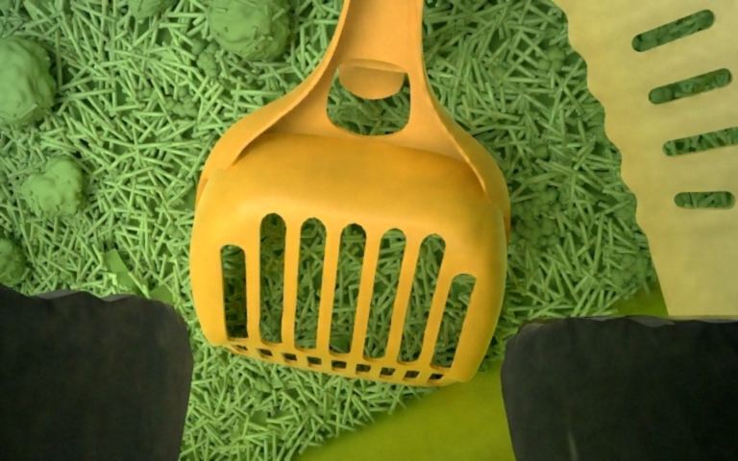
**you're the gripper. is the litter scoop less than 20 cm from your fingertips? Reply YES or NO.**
YES.

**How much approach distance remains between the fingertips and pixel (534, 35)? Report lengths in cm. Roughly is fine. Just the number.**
15

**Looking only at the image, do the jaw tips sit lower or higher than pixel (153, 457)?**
Higher.

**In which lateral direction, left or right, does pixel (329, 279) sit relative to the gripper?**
left

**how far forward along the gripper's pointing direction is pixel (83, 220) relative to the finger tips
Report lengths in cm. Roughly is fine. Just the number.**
16

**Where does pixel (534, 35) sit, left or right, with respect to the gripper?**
right

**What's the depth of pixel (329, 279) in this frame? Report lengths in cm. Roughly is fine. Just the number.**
21

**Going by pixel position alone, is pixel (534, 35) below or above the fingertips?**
Above.

